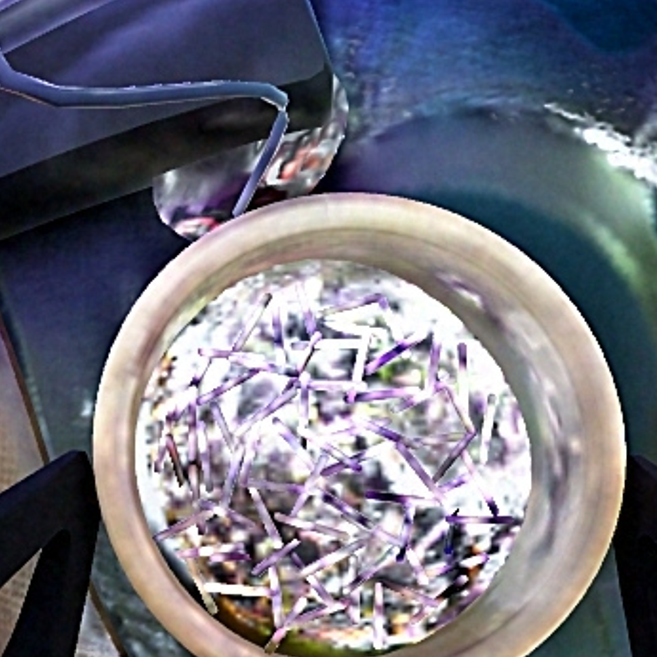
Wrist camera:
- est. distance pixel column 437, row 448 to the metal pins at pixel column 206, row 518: 4.2 centimeters
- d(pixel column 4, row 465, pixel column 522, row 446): 10.9 centimeters
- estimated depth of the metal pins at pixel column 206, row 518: 10.6 centimeters
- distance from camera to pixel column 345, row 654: 10.3 centimeters
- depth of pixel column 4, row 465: 12.5 centimeters
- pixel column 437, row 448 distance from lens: 10.6 centimeters
